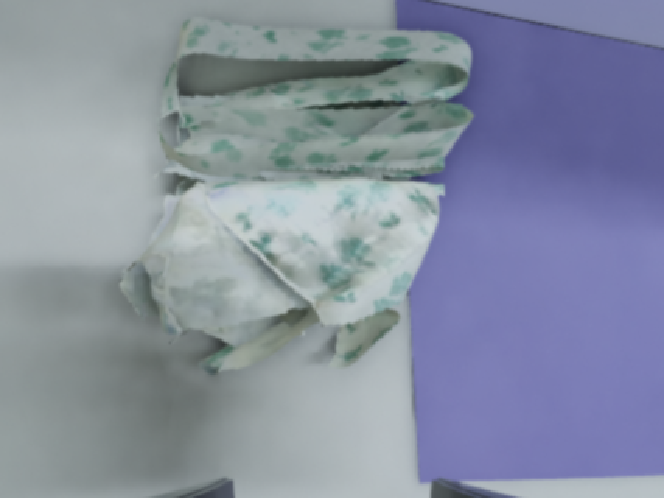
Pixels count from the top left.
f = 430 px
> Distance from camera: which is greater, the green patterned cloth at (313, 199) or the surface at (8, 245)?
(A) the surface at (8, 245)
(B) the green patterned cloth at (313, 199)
(A)
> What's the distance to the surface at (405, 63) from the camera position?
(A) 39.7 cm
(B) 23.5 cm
(B)
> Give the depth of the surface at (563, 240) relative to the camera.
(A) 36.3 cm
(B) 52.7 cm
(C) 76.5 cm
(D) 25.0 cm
(D)
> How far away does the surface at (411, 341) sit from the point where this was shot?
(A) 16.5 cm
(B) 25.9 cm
(B)
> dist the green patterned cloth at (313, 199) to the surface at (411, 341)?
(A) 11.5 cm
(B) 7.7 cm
(A)
